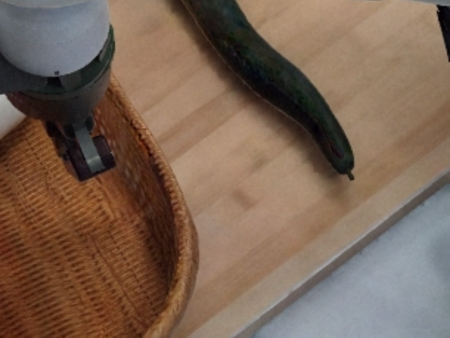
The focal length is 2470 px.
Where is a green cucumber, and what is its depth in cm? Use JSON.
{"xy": [306, 102], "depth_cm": 183.9}
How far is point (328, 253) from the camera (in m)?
1.806
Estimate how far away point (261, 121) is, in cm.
187.9
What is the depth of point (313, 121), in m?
1.831
